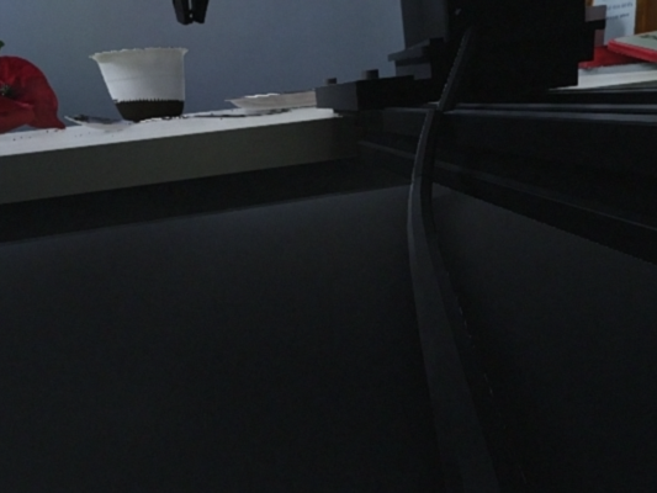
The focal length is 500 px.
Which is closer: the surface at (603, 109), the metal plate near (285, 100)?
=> The surface at (603, 109)
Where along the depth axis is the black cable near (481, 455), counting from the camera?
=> 0.037 m
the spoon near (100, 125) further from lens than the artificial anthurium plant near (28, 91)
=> No
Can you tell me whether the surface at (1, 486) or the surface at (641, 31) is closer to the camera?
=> The surface at (1, 486)
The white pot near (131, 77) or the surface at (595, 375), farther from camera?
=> The white pot near (131, 77)
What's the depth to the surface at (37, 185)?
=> 0.273 m
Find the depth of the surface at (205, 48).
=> 1.181 m
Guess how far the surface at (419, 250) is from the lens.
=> 0.089 m
